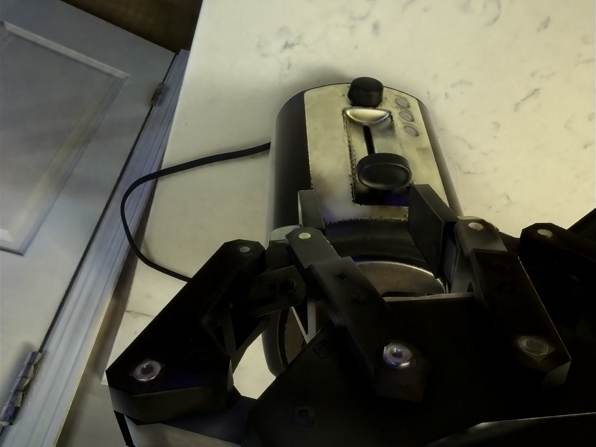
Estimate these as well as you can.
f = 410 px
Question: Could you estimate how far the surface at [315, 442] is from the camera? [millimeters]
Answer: Approx. 69 mm.

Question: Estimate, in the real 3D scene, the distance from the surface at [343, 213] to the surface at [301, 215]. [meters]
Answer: Approx. 0.11 m.

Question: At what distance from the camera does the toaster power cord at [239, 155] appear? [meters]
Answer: Approx. 0.42 m.

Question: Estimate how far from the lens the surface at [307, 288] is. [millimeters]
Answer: Approx. 110 mm.

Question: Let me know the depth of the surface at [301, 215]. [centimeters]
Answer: Approx. 15 cm.

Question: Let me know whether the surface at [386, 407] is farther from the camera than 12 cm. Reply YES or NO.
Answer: NO.

